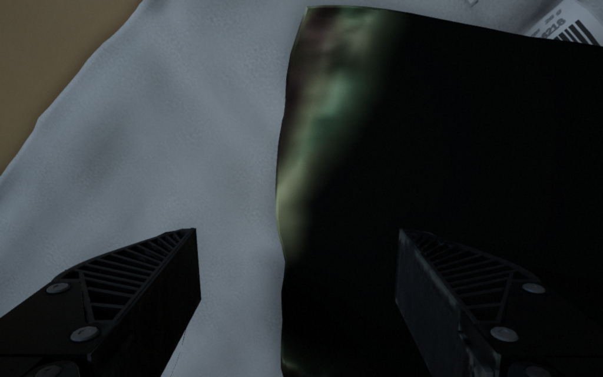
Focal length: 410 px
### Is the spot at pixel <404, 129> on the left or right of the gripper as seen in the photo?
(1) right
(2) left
(1) right

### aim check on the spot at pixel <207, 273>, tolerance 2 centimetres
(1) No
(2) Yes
(1) No

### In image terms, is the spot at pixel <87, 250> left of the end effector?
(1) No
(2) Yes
(2) Yes

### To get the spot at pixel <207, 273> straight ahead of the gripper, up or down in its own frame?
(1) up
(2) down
(2) down

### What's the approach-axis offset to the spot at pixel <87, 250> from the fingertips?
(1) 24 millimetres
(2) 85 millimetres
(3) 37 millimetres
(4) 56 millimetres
(1) 24 millimetres

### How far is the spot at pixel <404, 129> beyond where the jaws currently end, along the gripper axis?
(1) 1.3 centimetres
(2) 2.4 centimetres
(1) 1.3 centimetres

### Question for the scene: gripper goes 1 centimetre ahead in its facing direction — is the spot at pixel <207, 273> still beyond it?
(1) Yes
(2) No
(1) Yes

